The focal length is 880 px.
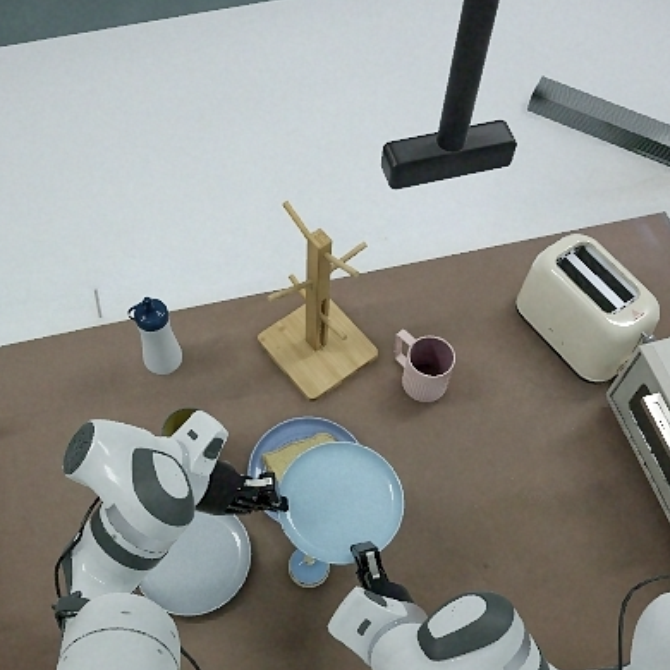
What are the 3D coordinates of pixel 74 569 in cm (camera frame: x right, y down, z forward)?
(-30.2, 27.2, 100.9)

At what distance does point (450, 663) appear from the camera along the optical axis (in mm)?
942

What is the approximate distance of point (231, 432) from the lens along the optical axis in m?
1.51

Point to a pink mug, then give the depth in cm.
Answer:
[423,365], 158.4 cm

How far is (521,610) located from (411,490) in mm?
256

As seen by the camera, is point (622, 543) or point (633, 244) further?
point (633, 244)

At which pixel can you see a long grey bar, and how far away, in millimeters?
[653, 136], 1829 millimeters

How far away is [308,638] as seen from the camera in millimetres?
1339

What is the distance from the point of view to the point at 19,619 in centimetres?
133.7

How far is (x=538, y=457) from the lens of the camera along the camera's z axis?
4.942ft

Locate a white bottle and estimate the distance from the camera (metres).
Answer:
(165, 346), 1.496 metres

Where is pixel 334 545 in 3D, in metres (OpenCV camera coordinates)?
(-0.001, 0.303, 1.257)

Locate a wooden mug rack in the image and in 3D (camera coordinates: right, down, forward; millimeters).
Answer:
(328, 356), at (-11, 39, 1576)

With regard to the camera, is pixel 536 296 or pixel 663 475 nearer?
pixel 663 475

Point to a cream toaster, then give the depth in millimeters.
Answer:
(607, 308), 1515 millimeters

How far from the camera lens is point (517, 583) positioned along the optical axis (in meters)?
1.40

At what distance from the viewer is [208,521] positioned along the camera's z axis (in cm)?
142.2

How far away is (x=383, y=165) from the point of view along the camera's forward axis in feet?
2.17

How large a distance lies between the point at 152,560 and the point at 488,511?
64.3 centimetres

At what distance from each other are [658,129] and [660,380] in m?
0.71

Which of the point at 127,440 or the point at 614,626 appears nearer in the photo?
the point at 127,440

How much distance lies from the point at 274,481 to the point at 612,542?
60.6 cm

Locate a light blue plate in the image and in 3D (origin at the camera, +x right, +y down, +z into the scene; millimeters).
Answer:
(320, 493), at (-22, 235, 1294)
